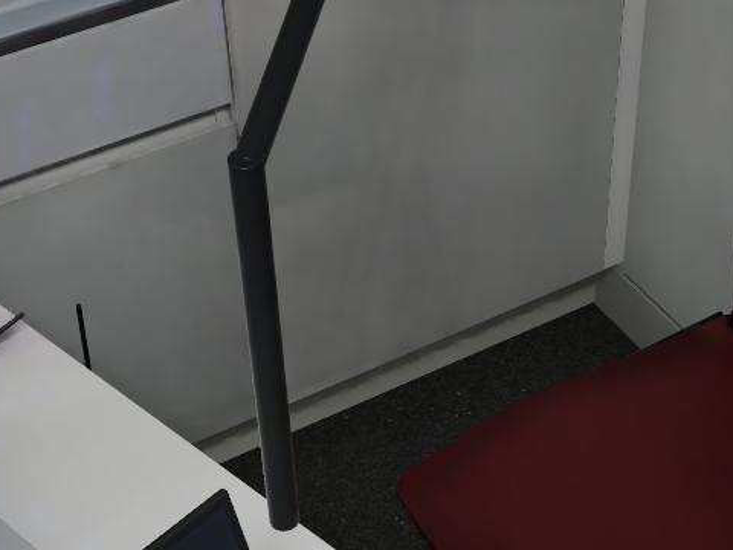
Input: Please compare the surface at column 643, row 29 and the surface at column 11, row 54 and say which is nearer to the camera. Format: JSON
Output: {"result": "surface at column 11, row 54"}
Input: Find the distance between the surface at column 394, row 315 and the camera. Give it in meters. Format: JSON
Output: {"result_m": 2.39}
Input: What is the distance between the camera and the surface at column 686, row 520? Give it in meters. Format: JSON
Output: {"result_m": 1.69}
Input: From the camera, how far is the surface at column 177, row 352? Give it in meters. Format: JSON
Output: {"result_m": 2.21}
Input: Give me the range from the camera to the surface at column 432, row 66. Give it in meters. Format: JSON
Output: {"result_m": 2.14}
